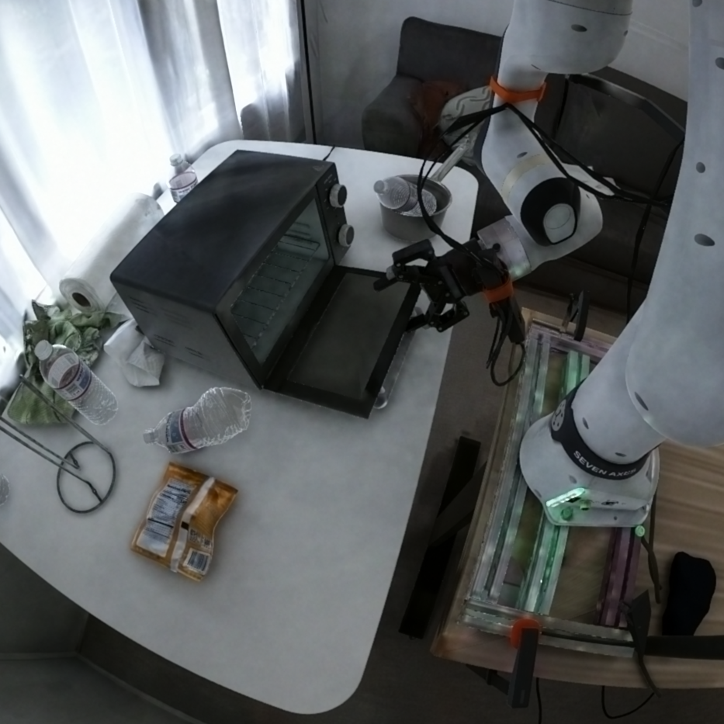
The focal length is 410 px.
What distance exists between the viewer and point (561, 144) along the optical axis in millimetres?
1637

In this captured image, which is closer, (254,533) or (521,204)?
(521,204)

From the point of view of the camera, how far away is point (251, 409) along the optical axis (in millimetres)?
624

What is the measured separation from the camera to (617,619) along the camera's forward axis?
0.41 meters

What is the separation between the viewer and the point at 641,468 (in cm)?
39.3

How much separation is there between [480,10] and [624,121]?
90.0 cm

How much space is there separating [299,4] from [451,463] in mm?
2162

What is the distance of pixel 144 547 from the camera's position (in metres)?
0.47

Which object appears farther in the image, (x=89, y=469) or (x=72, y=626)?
(x=72, y=626)

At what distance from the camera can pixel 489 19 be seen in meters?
1.50

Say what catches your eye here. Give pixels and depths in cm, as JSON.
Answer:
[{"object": "toaster oven", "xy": [254, 301], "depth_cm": 69.4}, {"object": "clear water bottle", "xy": [89, 393], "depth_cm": 53.6}, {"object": "black cloth", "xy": [698, 582], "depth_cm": 40.9}, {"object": "metal stand", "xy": [77, 465], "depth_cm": 55.8}, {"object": "crumpled white paper towel", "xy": [122, 346], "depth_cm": 62.5}, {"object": "orange snack bag", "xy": [186, 528], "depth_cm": 48.7}]

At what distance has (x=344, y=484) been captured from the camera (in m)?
0.56

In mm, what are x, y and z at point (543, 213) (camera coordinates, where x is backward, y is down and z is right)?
(-429, -174, 212)

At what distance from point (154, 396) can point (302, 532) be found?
340mm

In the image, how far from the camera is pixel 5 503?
0.51 meters

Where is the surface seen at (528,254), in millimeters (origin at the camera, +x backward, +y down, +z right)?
(-516, -146, 226)

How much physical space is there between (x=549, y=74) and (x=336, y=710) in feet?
8.54

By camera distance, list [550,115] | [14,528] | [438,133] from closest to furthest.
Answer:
1. [14,528]
2. [438,133]
3. [550,115]
